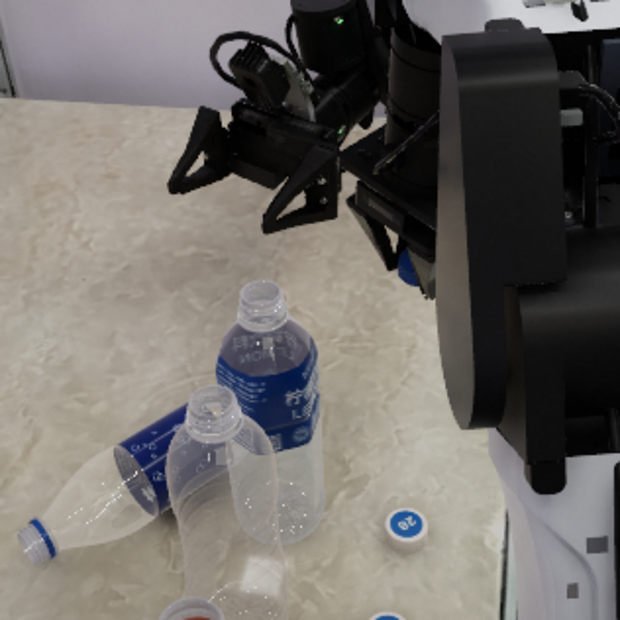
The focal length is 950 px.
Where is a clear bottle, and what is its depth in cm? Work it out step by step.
Location: (218, 448)
Opposite edges: (178, 528), (278, 514)
Size in the image = √((278 − 178)² + (528 − 514)²) = 101 px
Physical size ≈ 5.8 cm
Depth = focal length × physical size / size in the image = 950 × 5.8 / 101 = 54.6 cm
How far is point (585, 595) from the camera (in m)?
0.300
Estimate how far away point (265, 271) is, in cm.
93.7
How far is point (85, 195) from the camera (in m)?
1.074
